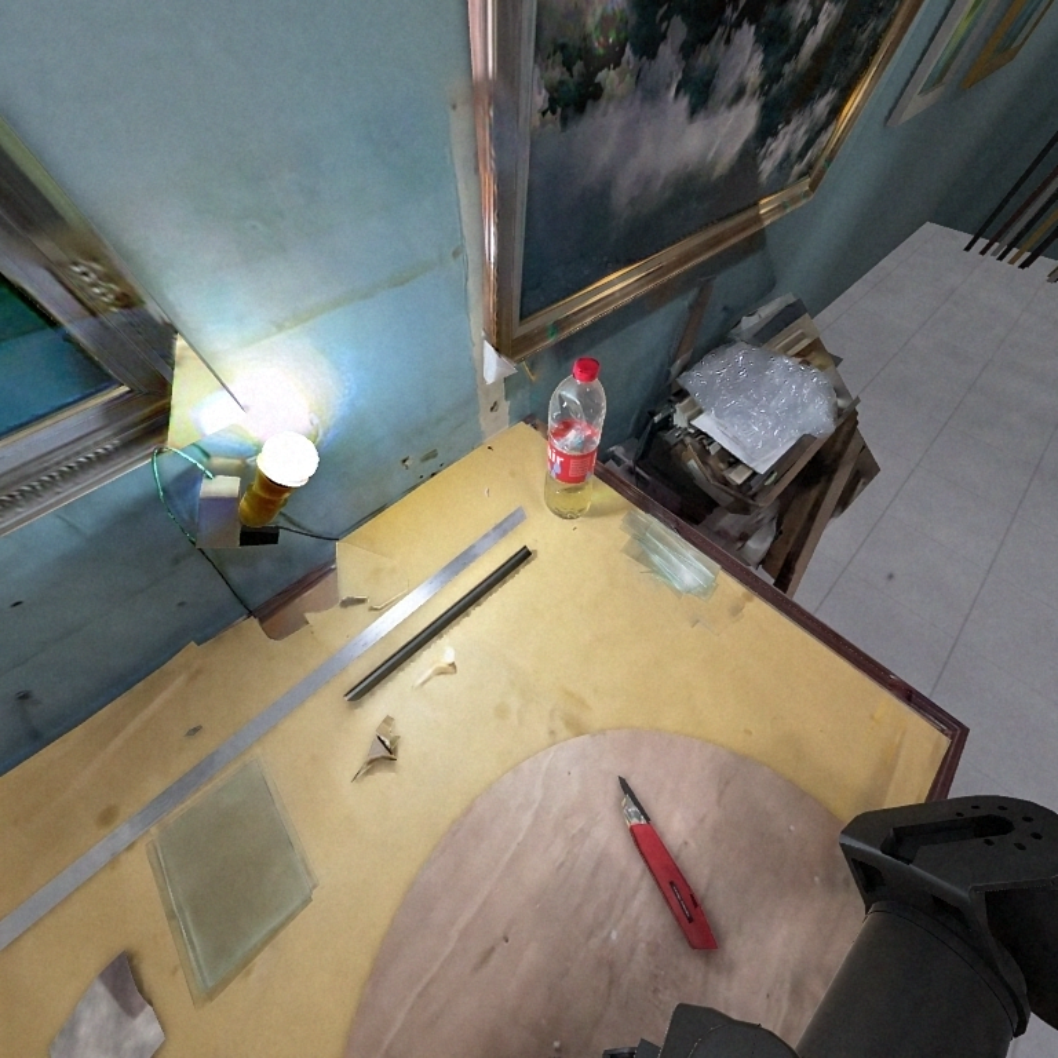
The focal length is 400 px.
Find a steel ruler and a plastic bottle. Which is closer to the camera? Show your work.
Steel ruler: pixel (57, 890), depth ~ 45.6 cm
Plastic bottle: pixel (562, 485), depth ~ 66.5 cm
Compare the depths: 45.6 < 66.5
Closer to the camera: steel ruler
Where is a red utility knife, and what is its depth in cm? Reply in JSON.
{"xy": [638, 824], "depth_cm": 49.0}
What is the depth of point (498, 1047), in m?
0.400
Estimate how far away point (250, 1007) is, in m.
0.414
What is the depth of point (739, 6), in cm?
58.9
